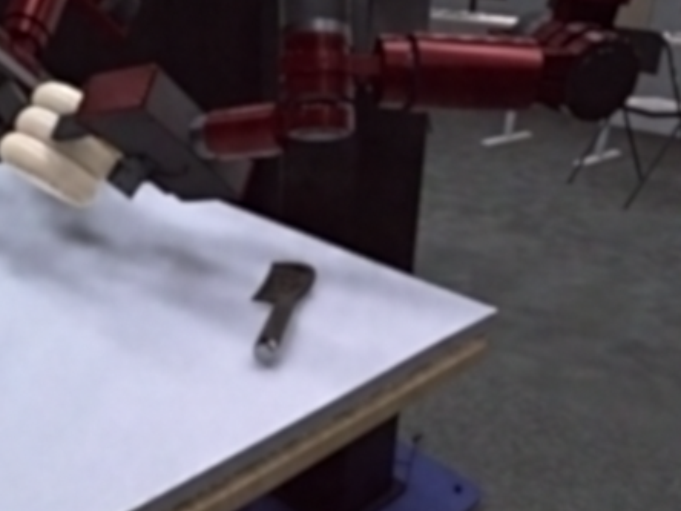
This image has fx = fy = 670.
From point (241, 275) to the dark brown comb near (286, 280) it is 5.5 centimetres.
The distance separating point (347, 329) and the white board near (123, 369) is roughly 19.2 centimetres.
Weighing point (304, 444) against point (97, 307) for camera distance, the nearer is point (304, 444).
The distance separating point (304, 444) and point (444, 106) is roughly 31.2 centimetres.
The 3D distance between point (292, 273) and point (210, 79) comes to 158.4 centimetres.
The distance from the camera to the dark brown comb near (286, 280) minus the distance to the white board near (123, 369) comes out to 15.4 centimetres.
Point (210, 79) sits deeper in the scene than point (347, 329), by 154.4 centimetres.
